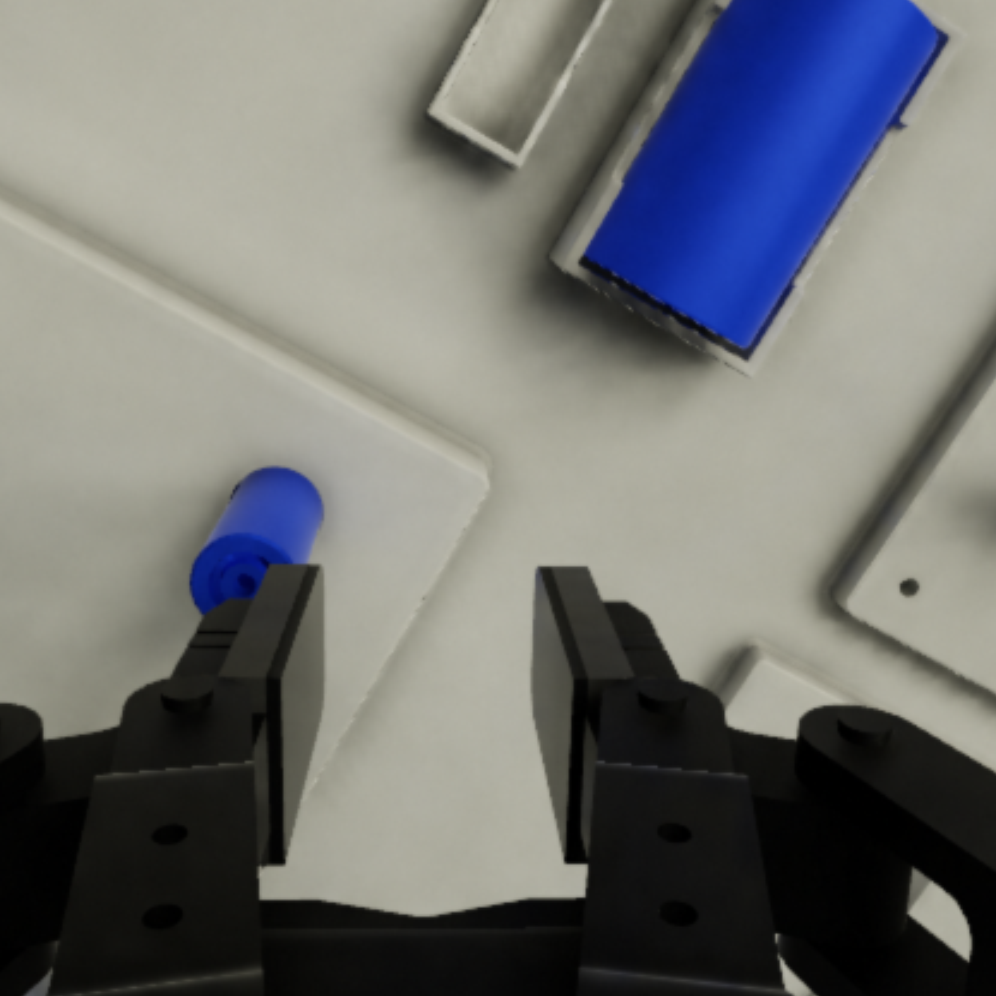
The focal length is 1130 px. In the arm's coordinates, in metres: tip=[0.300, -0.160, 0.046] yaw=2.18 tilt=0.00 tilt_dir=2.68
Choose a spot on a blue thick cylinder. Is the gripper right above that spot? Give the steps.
Blue thick cylinder: pixel (670, 234)
Going straight down, the gripper lands at: (430, 518)
Error right in the image: about 0.037 m
Error up in the image: about 0.053 m
Image right, in the arm's axes = (cos(yaw), sin(yaw)) = (cos(2.18), sin(2.18)) = (-0.572, 0.820)
Image up, in the arm's axes = (-sin(yaw), cos(yaw)) = (-0.820, -0.572)
Move = error right * image right + error up * image up = 0.037 * (-0.572, 0.820) + 0.053 * (-0.820, -0.572) = (-0.065, 0.000) m
Goal = tip + move = (0.300, -0.160) + (-0.065, 0.000) = (0.235, -0.160) m
Distance to move = sqrt((-0.065)^2 + 0.000^2) = 0.065 m
Lined up (within 0.02 m)? 0.065 >= 0.02, so no
